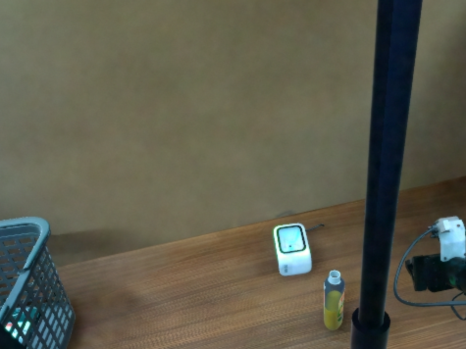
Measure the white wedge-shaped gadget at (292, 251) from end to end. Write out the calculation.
Physical size ~ 13.9 cm
Edge pixels: (288, 224), (297, 274)
Apparent size = sqrt((297 - 288)**2 + (274 - 224)**2) = 51 px
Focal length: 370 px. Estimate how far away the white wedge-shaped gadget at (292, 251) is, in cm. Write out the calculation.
Distance from the camera = focal length * physical size / apparent size = 370 * 13.9 / 51 = 100.8 cm
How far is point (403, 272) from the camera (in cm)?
99.6
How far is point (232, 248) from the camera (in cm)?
111.6
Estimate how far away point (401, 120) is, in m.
0.194
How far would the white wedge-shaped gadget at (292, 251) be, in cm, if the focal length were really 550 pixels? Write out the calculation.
Distance from the camera = focal length * physical size / apparent size = 550 * 13.9 / 51 = 149.9 cm
